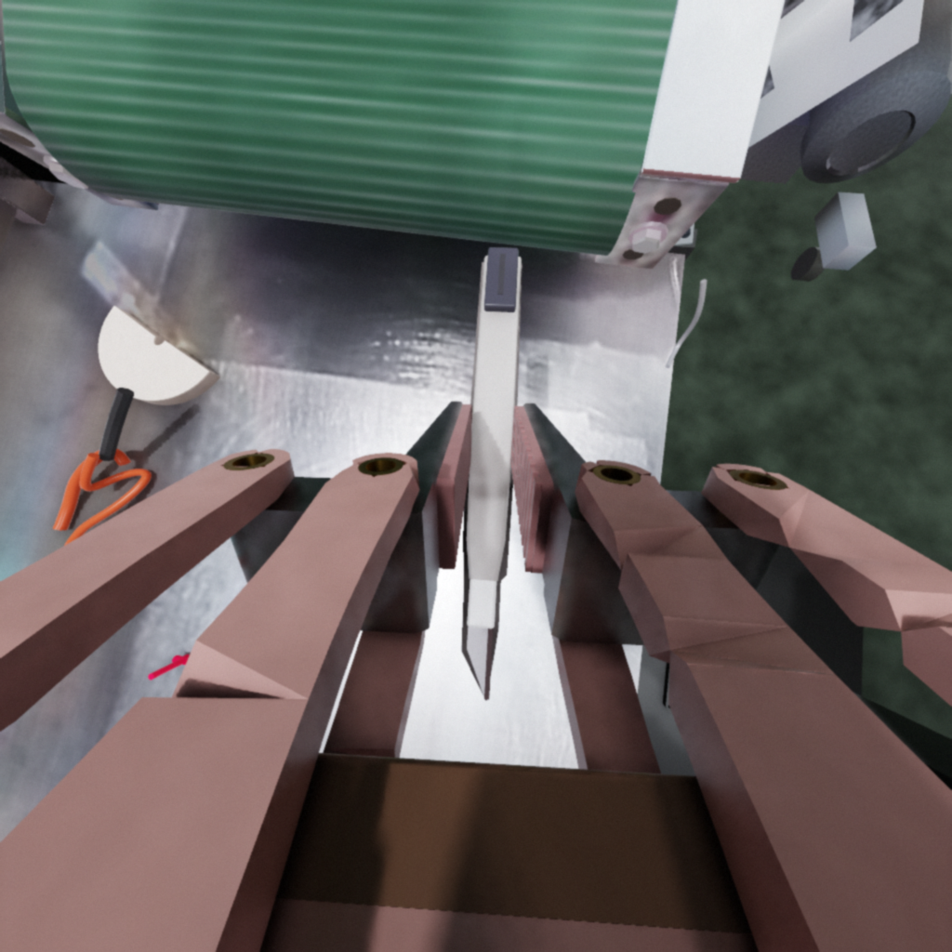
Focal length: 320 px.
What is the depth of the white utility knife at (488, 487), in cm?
11.3
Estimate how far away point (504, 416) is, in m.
0.113
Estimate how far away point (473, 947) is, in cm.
1.3
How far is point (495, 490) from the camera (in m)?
0.106
